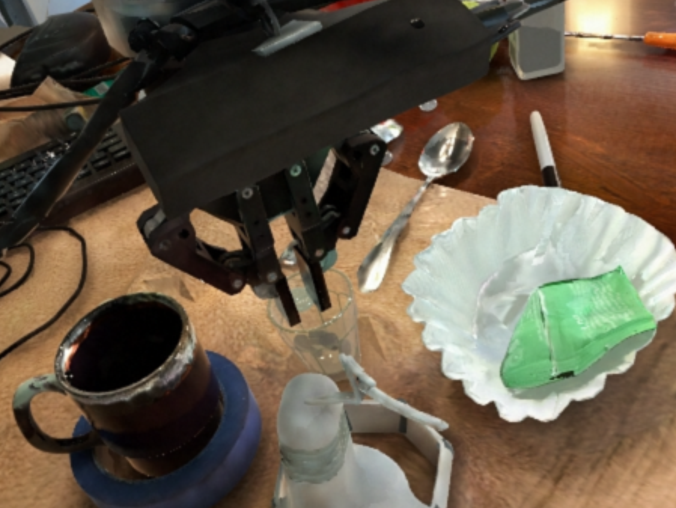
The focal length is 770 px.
Camera-to-green sachet at x=578, y=311 range? Give it in inches. Roughly is fine. -> 17 inches.
What's the depth of the silver spoon at x=440, y=146 in this frame? Give it in inches. Roughly is fine. -> 25 inches.
Which of the two, the marker at x=547, y=153 or the blue tape roll at x=140, y=505, is further from the camera? -> The marker.
